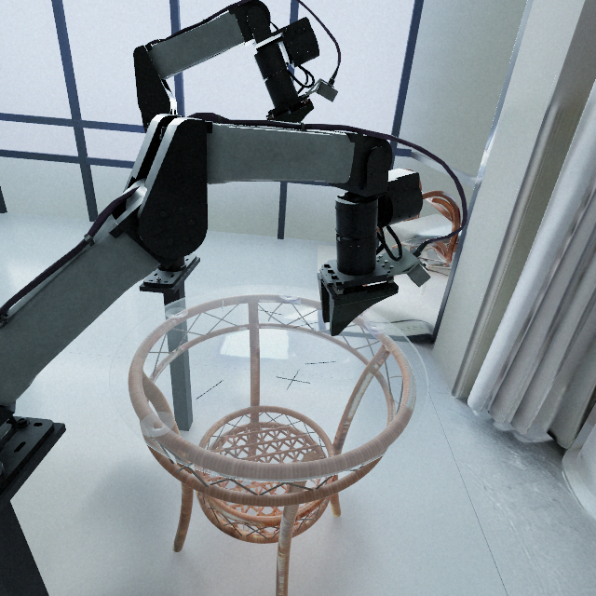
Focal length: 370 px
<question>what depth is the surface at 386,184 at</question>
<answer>18 in</answer>
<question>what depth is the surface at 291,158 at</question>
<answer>16 in</answer>
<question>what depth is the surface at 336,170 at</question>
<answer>17 in</answer>
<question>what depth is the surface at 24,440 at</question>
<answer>18 in</answer>
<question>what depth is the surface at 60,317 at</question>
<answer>14 in</answer>
